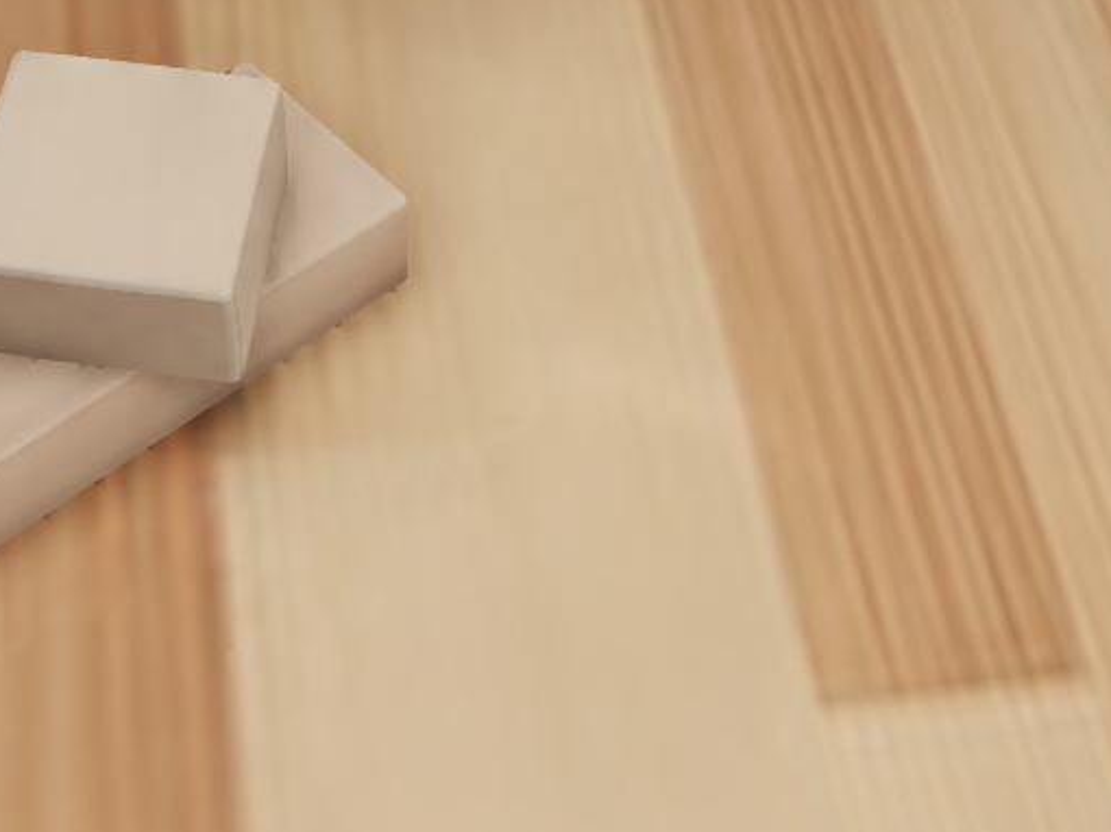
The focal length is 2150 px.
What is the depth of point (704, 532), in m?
0.234
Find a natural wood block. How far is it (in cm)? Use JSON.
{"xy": [147, 175], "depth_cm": 21.7}
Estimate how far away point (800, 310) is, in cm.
25.2
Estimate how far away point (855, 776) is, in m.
0.219
